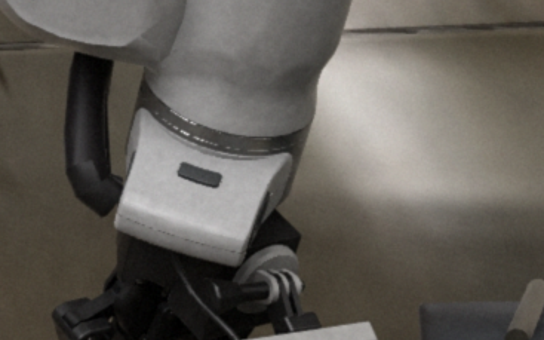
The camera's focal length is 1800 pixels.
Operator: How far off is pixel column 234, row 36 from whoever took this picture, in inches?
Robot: around 32.6 in
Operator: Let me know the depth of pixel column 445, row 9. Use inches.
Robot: around 49.5 in
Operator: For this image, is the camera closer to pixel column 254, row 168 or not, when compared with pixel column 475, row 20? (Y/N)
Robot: Y
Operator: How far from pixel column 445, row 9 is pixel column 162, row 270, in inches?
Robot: around 16.6 in
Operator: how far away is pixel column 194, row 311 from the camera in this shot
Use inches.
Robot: around 35.6 in
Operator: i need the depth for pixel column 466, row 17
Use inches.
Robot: around 49.5 in
